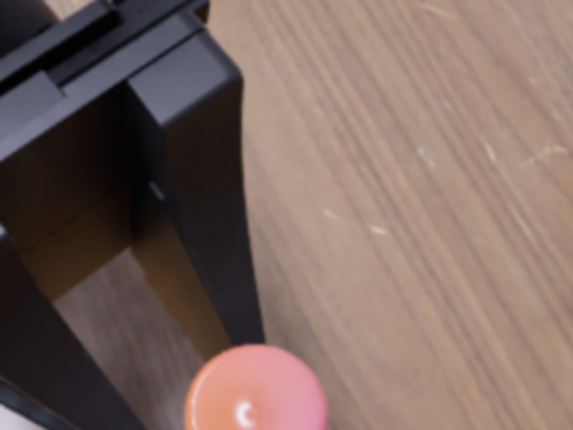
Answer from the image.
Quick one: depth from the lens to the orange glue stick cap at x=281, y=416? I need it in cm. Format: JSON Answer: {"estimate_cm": 17.8}
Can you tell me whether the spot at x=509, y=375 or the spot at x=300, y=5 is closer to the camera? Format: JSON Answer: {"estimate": "spot at x=509, y=375"}
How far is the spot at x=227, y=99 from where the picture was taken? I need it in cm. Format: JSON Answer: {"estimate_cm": 19.0}
